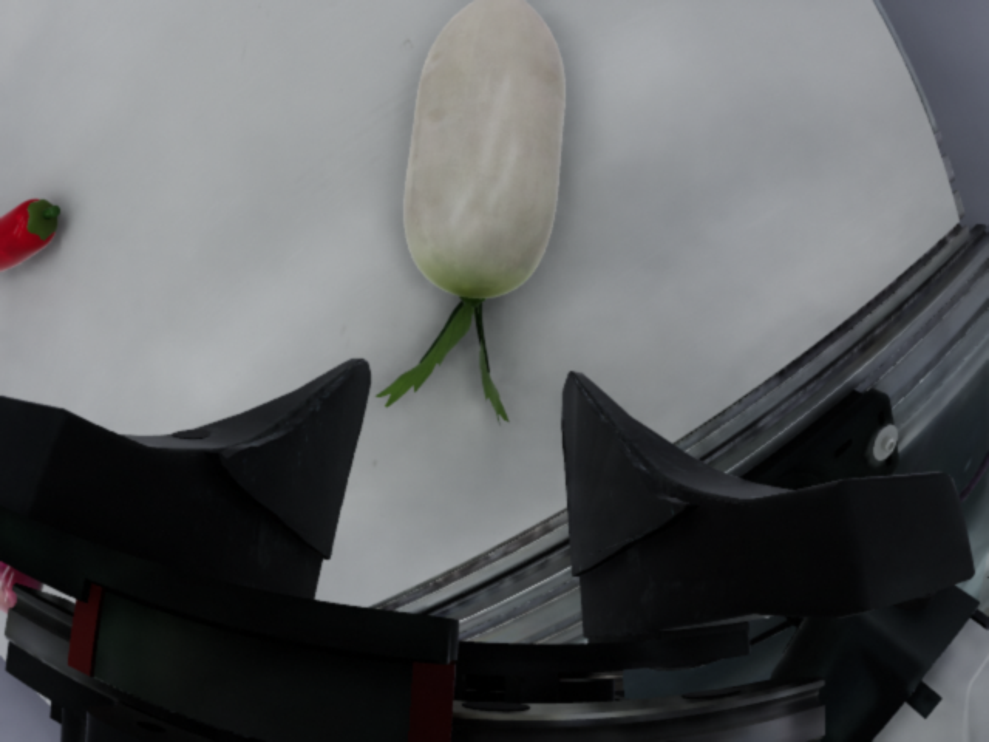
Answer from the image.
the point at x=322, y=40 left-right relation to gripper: Left.
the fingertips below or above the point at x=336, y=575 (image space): Above.
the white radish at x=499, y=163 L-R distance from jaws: Right: 0.7 centimetres.
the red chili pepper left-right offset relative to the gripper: Left: 25.9 centimetres.
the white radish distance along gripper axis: 5.8 centimetres.
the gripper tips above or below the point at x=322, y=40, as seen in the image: Below.
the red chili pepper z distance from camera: 16.5 centimetres.
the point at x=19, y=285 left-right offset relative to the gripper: Left: 30.3 centimetres.
